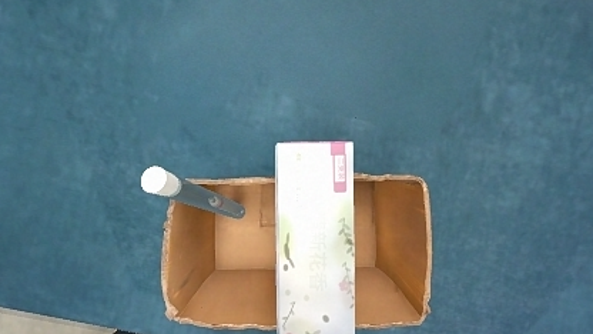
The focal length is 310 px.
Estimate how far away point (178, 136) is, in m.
0.443
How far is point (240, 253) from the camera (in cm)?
43.3
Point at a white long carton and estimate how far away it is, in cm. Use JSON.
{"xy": [302, 224], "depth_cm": 24.0}
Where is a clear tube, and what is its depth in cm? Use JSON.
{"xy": [208, 197], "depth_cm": 30.3}
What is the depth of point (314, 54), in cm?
44.7
